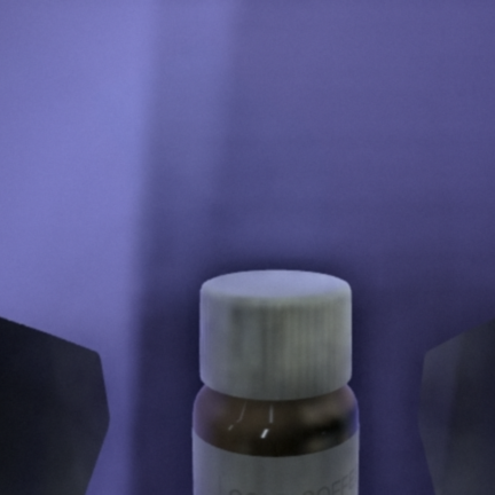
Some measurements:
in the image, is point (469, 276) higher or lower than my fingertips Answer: higher
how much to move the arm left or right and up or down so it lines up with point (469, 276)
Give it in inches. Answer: right by 1.3 and up by 0.1
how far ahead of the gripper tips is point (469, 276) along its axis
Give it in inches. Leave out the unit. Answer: 0.9
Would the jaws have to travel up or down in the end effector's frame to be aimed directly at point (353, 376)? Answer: down
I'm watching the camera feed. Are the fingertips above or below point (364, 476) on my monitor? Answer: above
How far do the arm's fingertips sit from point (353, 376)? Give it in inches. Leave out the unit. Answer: 1.0
